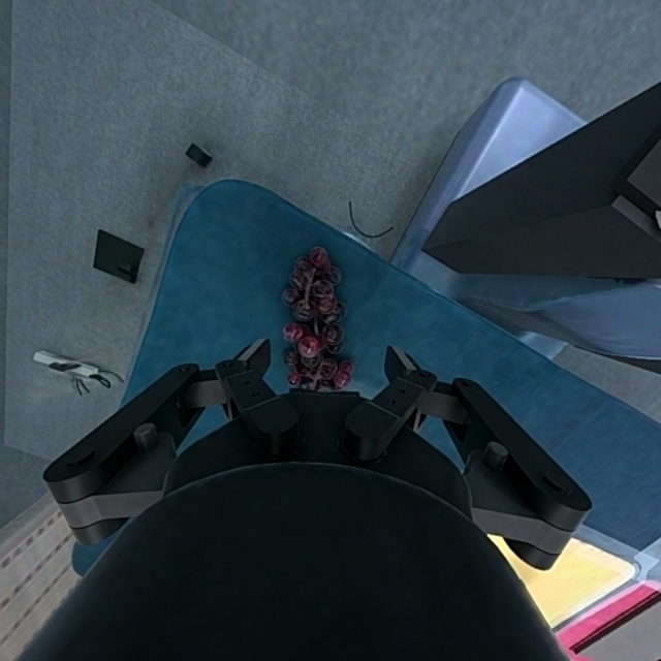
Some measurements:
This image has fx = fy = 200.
Input: Please report the left/right offset of point column 506, row 338 from the gripper. In m, please. Leave out the unit. Count right as positive.
Output: +0.196
Input: how far forward along the tool axis is point column 506, row 338 relative to the finger tips
In m, please. Leave out the unit.
Output: 0.072
Input: Which ways, and how much each, should the gripper shift so its fingertips land on point column 373, row 370? In m, please. Leave out the unit. Use signs: + is right and down and forward.
Output: (+0.051, +0.055, +0.070)
Input: How far does point column 225, row 181 sit to either side of the jaws? In m, please. Leave out the unit. Count right as positive.
Output: -0.096
Input: What is the projected distance from the fingertips to point column 225, row 181 along the approach direction? In m, please. Leave out the unit.
Output: 0.076
